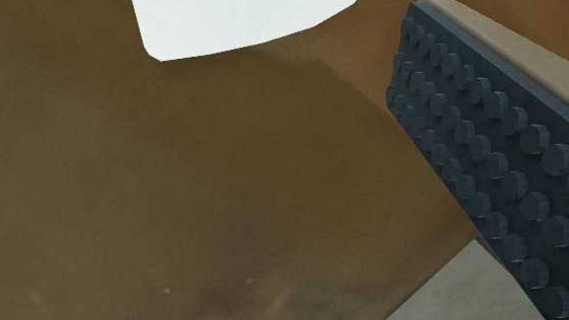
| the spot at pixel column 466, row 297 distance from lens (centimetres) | 153 |
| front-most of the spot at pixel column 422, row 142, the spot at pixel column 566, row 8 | spot at pixel column 422, row 142 |
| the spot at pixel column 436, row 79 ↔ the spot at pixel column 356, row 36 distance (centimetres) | 6 |
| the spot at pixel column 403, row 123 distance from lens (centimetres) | 9 |
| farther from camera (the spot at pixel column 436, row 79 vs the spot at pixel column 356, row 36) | spot at pixel column 356, row 36 |
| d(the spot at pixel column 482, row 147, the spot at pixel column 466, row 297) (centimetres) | 160 |
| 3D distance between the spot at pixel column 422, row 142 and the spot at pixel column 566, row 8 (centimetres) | 9 |
